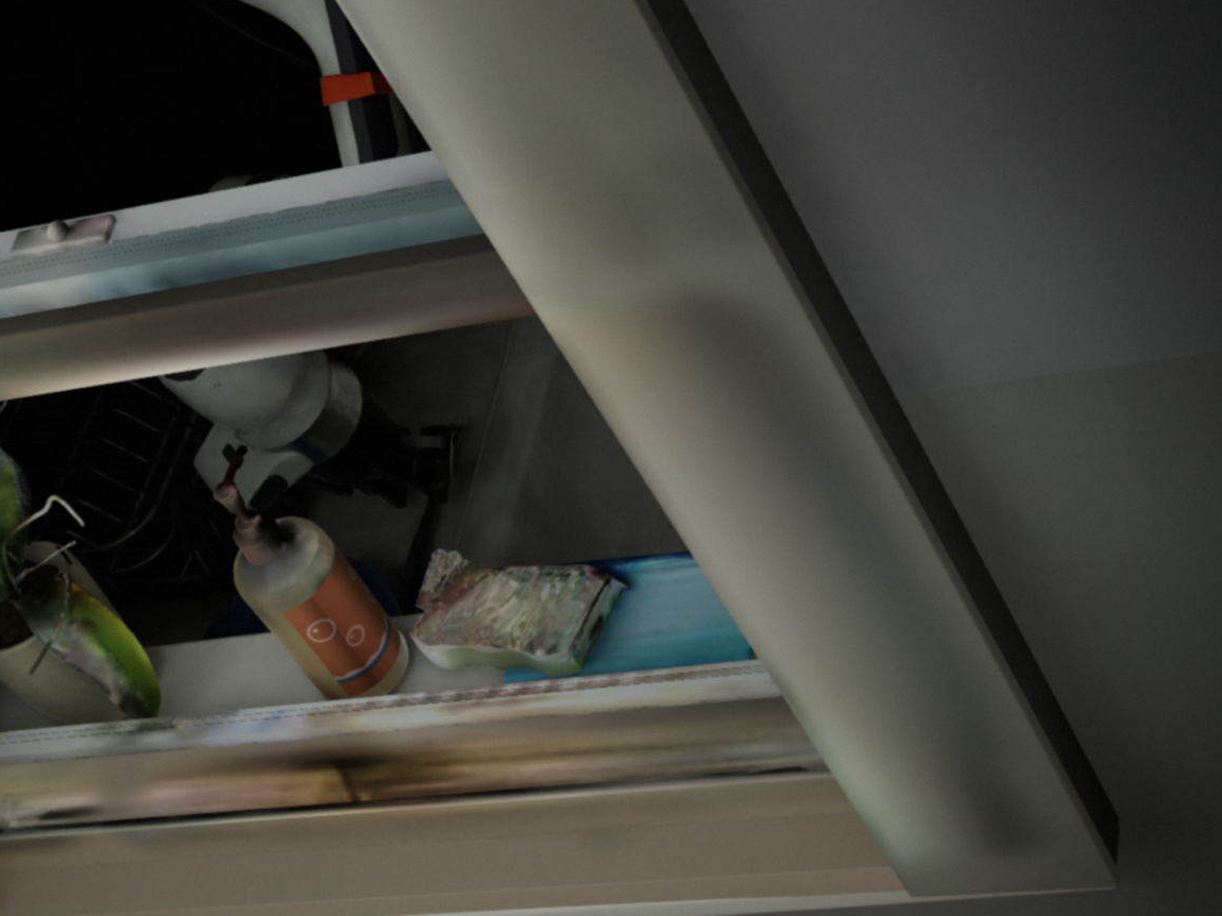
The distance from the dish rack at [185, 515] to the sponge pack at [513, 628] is 0.53 m.
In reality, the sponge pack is 0.06 m wide.
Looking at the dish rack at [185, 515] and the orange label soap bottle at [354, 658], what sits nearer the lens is the orange label soap bottle.
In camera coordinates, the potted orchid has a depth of 1.77 m.
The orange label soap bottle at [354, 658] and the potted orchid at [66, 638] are 0.18 m apart.
